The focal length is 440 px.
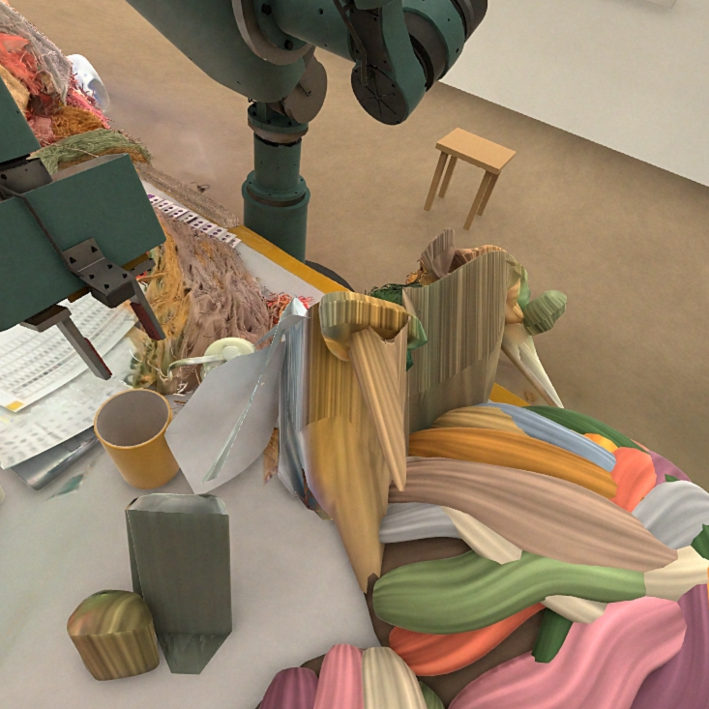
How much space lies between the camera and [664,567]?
414mm

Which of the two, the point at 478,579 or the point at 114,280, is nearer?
the point at 114,280

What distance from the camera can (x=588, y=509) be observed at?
438 mm

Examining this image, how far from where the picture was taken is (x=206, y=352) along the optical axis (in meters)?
0.537

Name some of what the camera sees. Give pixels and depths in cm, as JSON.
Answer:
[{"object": "folded paper", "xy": [221, 462], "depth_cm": 40.2}, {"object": "yellow cup", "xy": [143, 410], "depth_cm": 57.6}, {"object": "olive striped block", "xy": [103, 642], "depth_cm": 40.0}, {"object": "dark grey-green bag", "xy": [186, 541], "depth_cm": 38.3}, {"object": "green thread skein", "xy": [86, 145], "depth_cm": 102.8}]

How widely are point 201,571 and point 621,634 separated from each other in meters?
0.381

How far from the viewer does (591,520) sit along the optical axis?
430 millimetres

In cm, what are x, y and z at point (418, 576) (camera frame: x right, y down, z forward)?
(6.8, 23.7, 47.2)

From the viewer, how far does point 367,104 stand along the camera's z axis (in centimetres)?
49.0

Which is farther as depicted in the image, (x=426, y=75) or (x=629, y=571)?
(x=426, y=75)

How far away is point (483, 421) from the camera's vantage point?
58.0 cm

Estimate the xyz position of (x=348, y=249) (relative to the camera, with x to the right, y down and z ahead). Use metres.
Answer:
(-0.028, -0.493, 2.075)

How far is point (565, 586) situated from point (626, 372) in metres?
1.707

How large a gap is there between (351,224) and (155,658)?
2003 mm

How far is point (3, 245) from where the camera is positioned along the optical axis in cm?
29.6

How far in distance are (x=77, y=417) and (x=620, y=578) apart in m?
0.669

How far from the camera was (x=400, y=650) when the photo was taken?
470 mm

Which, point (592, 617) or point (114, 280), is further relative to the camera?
point (592, 617)
